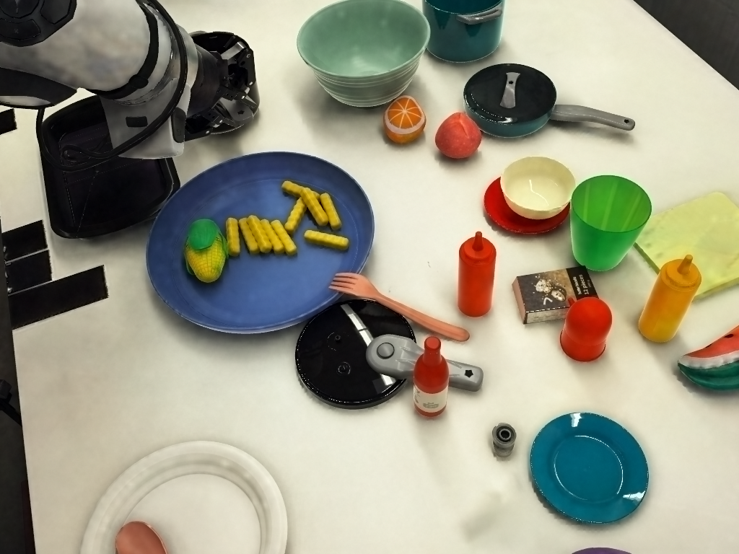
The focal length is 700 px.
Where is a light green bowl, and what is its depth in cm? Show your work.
Pixel: (353, 58)
Edge pixels: (307, 19), (415, 73)
Size in pixels = √((415 - 307)² + (73 - 19)²) = 121 px
Real size ≈ 16.2 cm
Depth = focal length × real size / size in pixels = 700 × 16.2 / 121 = 93.7 cm
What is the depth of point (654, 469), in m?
0.61
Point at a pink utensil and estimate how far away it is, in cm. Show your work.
Pixel: (356, 289)
Edge pixels: (334, 277), (468, 332)
Size in pixels = √((468 - 334)² + (332 - 277)²) = 145 px
Real size ≈ 14.6 cm
Depth = focal length × real size / size in pixels = 700 × 14.6 / 145 = 70.5 cm
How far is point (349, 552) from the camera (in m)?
0.59
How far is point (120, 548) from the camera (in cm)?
59.4
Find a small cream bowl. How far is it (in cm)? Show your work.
Pixel: (540, 190)
Edge pixels: (503, 172), (569, 201)
Size in pixels = √((569 - 503)² + (201 - 172)²) = 72 px
Real size ≈ 7.9 cm
Depth = focal length × real size / size in pixels = 700 × 7.9 / 72 = 76.8 cm
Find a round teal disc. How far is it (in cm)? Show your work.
Pixel: (605, 468)
Edge pixels: (530, 468), (647, 468)
Size in pixels = 647 - 530 = 117 px
Real size ≈ 9.9 cm
Depth = focal length × real size / size in pixels = 700 × 9.9 / 117 = 59.2 cm
